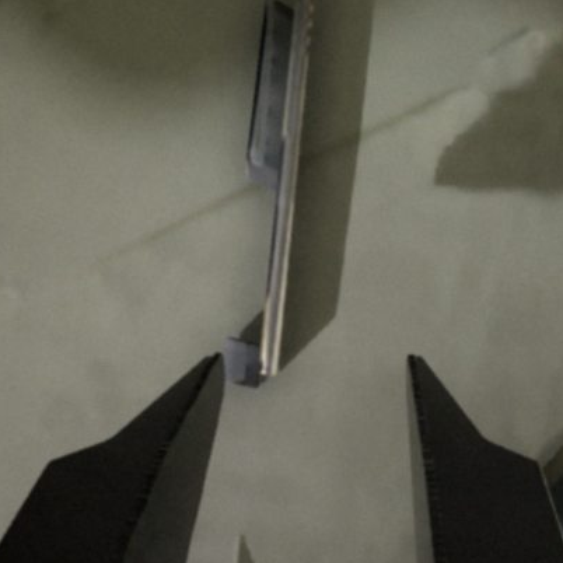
the point at [273, 171] horizontal side vs hand: left
the point at [287, 228] forward offset from fingertips along the gripper's pointing direction (inches): 2
the point at [273, 171] camera distance (inches): 7
